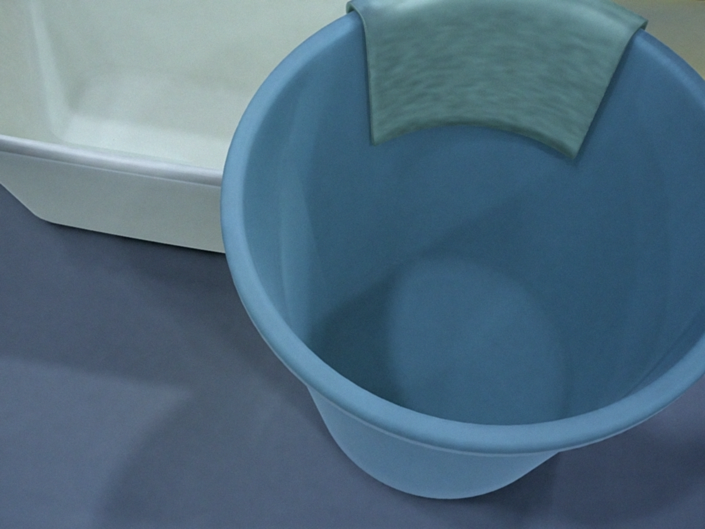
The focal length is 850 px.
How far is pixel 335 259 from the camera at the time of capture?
565 millimetres

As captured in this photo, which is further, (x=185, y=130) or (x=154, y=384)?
(x=185, y=130)

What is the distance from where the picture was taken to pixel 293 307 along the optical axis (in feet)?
1.636

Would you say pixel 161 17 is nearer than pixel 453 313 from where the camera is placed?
No

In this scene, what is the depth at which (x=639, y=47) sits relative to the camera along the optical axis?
41.9 centimetres

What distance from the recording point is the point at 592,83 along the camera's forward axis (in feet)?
1.457

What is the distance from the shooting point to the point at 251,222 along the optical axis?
39.2 cm

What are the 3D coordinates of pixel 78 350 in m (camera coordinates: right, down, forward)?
(-0.196, 0.062, 0.608)

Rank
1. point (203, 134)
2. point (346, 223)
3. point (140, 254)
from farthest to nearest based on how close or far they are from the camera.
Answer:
point (203, 134), point (140, 254), point (346, 223)

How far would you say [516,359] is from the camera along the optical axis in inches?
23.58

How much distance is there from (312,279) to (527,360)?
0.170 m

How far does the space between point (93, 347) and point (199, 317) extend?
7.7 cm

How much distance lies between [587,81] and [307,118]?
0.485 feet

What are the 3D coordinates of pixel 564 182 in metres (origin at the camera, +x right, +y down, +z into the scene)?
(0.129, -0.050, 0.518)

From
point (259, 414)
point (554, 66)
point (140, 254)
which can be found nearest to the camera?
point (554, 66)

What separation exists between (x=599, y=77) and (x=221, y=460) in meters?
0.340

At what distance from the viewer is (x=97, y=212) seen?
60.2cm

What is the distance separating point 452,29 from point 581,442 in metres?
0.224

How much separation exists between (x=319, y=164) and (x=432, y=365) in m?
0.189

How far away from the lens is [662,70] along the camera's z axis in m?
0.415

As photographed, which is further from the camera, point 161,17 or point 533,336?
point 161,17

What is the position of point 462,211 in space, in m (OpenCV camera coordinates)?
(0.076, -0.036, 0.584)

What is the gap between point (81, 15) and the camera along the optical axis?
2.192 ft
